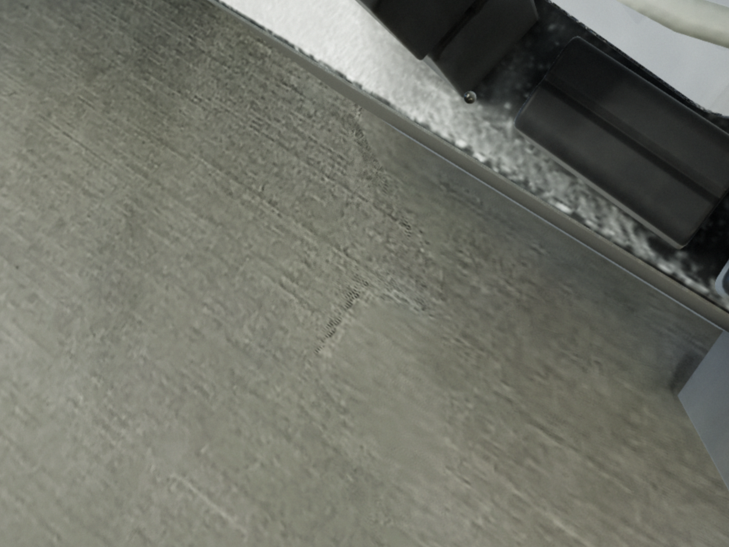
**Question:** Of pixel (620, 431) and pixel (194, 469), which sits deeper in the scene?
[a] pixel (620, 431) [b] pixel (194, 469)
**Answer:** b

**Question:** is pixel (0, 546) closer than 290 cm to the camera
[a] Yes [b] No
**Answer:** a

**Question:** I want to know how far pixel (581, 293) is from the camera.
[a] 115 cm [b] 491 cm [c] 237 cm [d] 1015 cm
**Answer:** a

**Question:** How far off is pixel (83, 219) from pixel (164, 355)?
[a] 14 cm [b] 27 cm [c] 7 cm
**Answer:** b

